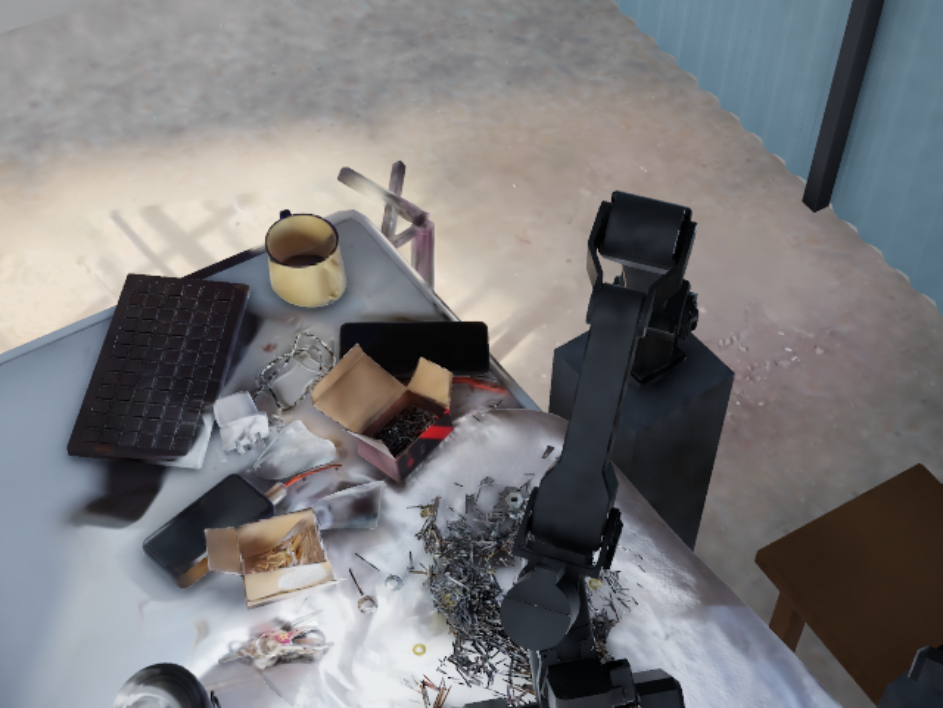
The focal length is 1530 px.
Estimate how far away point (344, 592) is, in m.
1.47
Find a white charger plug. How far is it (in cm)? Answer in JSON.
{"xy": [236, 425], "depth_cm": 155.1}
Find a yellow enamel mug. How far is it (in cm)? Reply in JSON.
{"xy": [321, 270], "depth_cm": 166.0}
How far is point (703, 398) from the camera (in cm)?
164.8
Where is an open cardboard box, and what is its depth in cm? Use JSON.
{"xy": [257, 584], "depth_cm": 139.1}
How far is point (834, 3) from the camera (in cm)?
280.2
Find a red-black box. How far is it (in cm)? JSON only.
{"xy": [349, 394], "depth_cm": 157.8}
